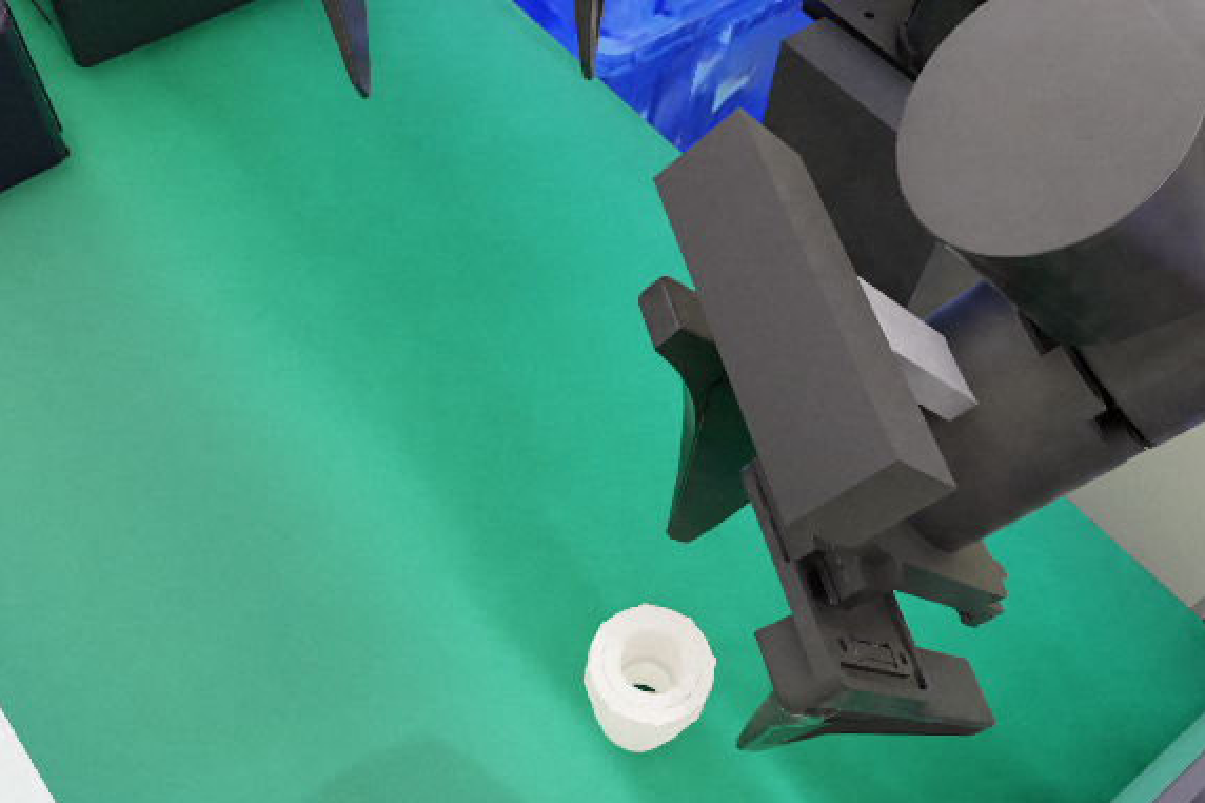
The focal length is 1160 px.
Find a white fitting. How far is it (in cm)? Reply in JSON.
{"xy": [647, 639], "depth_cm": 41.6}
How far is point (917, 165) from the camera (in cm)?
22.2
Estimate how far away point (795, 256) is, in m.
0.230
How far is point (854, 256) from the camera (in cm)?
71.9
